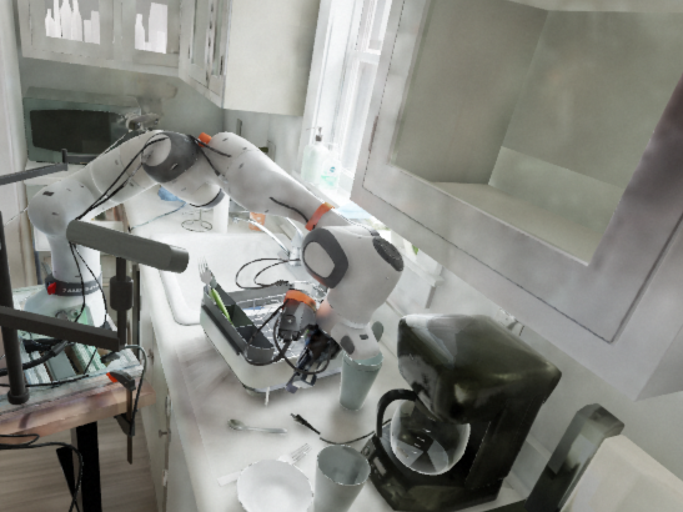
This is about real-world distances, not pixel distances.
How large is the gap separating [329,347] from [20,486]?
1592 millimetres

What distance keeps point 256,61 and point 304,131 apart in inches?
11.89

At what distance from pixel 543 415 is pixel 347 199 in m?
0.99

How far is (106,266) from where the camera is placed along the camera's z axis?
2410 mm

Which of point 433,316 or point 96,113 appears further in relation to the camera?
point 96,113

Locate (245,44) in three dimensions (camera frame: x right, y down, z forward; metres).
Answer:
(-0.343, -0.740, 1.733)

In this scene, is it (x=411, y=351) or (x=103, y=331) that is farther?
(x=411, y=351)

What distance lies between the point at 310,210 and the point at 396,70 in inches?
11.52

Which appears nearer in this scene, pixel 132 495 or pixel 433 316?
pixel 433 316

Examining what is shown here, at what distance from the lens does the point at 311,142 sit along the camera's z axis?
1877 mm

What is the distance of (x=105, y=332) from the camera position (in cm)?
59.6

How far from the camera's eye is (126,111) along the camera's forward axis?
2.35m

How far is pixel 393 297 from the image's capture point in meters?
1.43

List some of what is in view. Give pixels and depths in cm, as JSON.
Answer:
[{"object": "small white bowl", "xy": [284, 487], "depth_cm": 86.1}, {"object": "black coffee maker", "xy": [468, 365], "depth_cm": 78.4}, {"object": "coffee jug", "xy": [447, 441], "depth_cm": 85.8}]

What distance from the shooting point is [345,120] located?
72.17 inches

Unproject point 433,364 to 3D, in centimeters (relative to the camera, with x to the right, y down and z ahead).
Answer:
(14.6, 17.4, 78.4)

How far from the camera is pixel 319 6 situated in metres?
1.80

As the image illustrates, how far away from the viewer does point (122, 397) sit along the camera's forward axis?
1085mm
